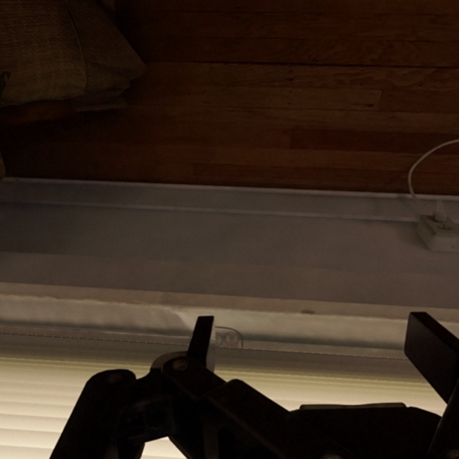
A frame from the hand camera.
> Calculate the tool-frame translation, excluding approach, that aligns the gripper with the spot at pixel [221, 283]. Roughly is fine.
left 6 cm, down 9 cm
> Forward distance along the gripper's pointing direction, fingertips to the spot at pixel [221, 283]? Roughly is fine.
~30 cm
